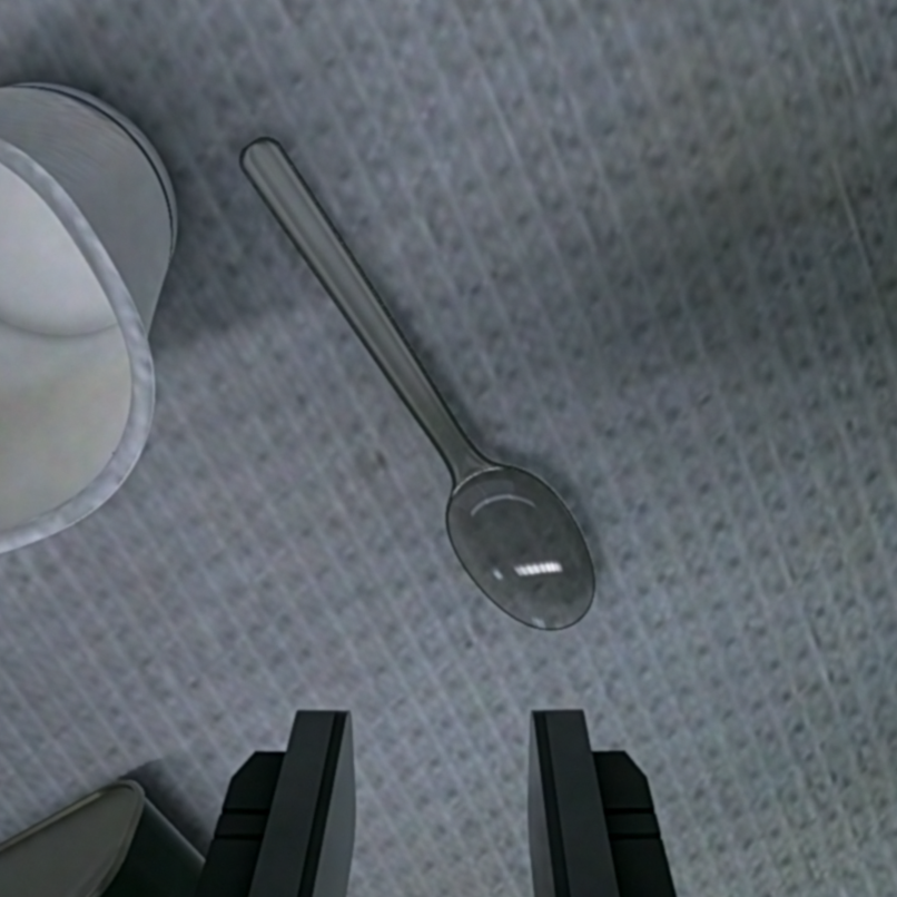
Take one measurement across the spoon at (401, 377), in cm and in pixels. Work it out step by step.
Real size ≈ 13.5 cm
Endpoints: (240, 152), (576, 623)
Size in the image = sqrt((576 - 240)^2 + (623 - 152)^2) = 579 px
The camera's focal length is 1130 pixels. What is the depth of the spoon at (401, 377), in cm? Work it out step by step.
Depth = focal length * real size / size in the image = 1130 * 13.5 / 579 = 26.3 cm
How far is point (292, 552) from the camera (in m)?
0.28
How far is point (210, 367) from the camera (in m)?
0.26
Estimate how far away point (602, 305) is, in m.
0.25
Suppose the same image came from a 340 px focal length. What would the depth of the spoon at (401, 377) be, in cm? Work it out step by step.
Depth = focal length * real size / size in the image = 340 * 13.5 / 579 = 7.9 cm
